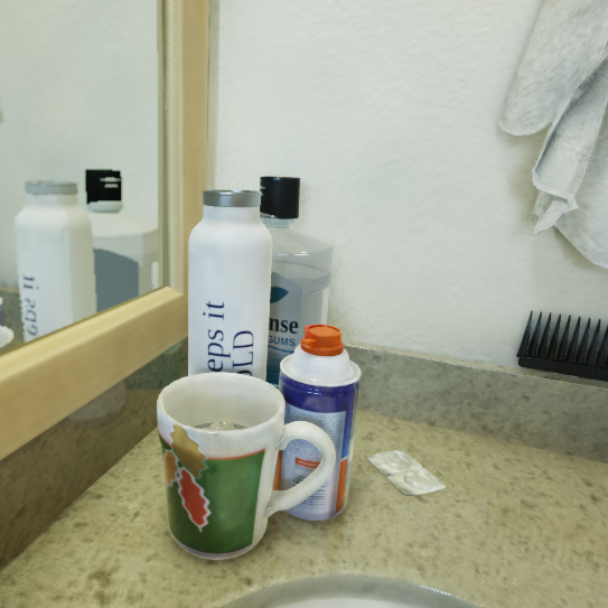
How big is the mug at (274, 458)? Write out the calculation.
Real span ~ 12.1 cm
Opposite edges: (163, 471), (335, 452)
Span in pixels = sqrt((335 - 163)**2 + (471 - 452)**2) = 173 px
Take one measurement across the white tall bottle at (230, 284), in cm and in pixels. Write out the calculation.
Real span ~ 7.1 cm
Opposite edges: (188, 284), (270, 284)
Span in pixels = 270 - 188 = 82 px
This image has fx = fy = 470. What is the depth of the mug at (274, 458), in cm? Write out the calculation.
Distance = focal length * real span / span in pixels = 470 * 12.1 / 173 = 32.9 cm
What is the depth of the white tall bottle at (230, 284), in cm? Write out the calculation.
Distance = focal length * real span / span in pixels = 470 * 7.1 / 82 = 40.7 cm
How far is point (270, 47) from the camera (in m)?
0.52
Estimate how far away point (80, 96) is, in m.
0.36
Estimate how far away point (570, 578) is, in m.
0.33
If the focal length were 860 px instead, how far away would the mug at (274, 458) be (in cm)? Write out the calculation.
Distance = focal length * real span / span in pixels = 860 * 12.1 / 173 = 60.2 cm
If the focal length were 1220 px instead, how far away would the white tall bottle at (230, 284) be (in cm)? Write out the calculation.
Distance = focal length * real span / span in pixels = 1220 * 7.1 / 82 = 105.6 cm
